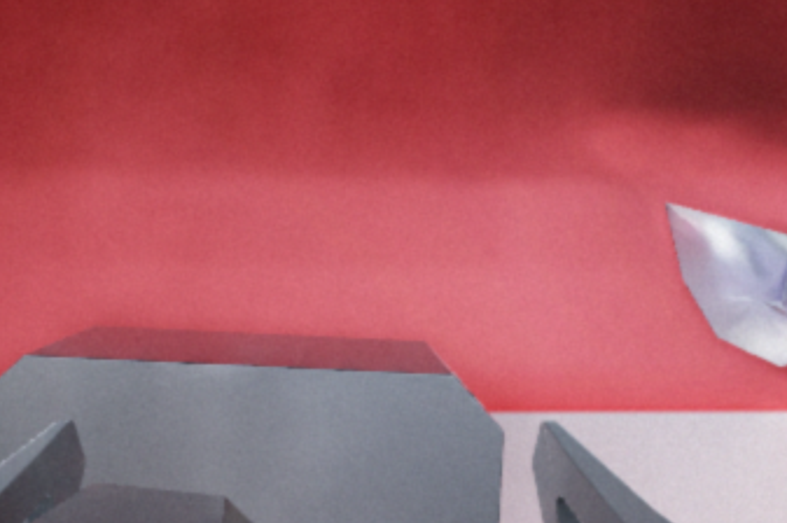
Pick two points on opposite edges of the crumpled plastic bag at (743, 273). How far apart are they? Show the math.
Actual size ≈ 24.3 cm
Edges: (722, 217), (778, 366)
Apparent size = sqrt((778 - 722)^2 + (366 - 217)^2) = 159 px
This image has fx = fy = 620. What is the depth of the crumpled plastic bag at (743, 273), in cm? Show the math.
Depth = focal length * actual size / apparent size = 620 * 24.3 / 159 = 94.8 cm
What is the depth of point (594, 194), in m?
0.938
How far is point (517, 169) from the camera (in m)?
0.937
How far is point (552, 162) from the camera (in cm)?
93.7
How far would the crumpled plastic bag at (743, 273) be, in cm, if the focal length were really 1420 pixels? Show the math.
Depth = focal length * actual size / apparent size = 1420 * 24.3 / 159 = 217.0 cm
